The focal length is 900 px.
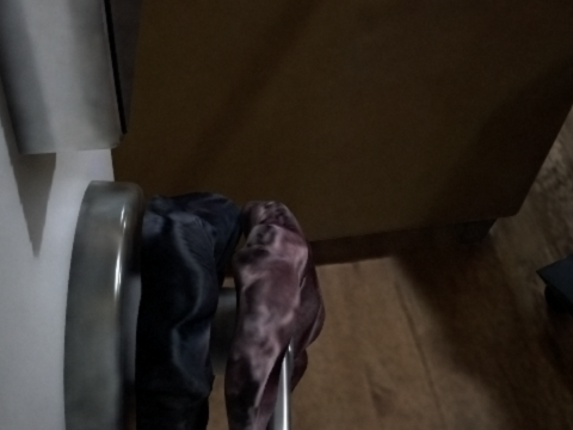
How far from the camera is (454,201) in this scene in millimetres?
1357

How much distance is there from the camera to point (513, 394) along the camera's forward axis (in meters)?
1.350

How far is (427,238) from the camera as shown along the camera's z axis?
4.969 feet

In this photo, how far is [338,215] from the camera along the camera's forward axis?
132.6cm

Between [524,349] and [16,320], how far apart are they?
130.0 cm

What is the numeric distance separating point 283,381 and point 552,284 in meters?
1.182

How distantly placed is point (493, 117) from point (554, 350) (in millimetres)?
413

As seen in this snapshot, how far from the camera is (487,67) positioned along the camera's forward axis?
1.128m

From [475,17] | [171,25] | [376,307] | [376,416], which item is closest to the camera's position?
[171,25]

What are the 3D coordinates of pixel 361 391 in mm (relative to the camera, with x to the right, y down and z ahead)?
(110, 260, 1336)

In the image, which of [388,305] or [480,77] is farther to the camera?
[388,305]

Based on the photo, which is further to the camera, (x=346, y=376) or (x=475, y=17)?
(x=346, y=376)

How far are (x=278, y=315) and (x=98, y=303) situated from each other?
51 millimetres

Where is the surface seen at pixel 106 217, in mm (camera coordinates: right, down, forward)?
(-51, 1, 258)

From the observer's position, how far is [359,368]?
1.358m

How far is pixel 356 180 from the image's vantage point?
1.266 meters

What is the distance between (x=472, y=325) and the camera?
1.418 meters
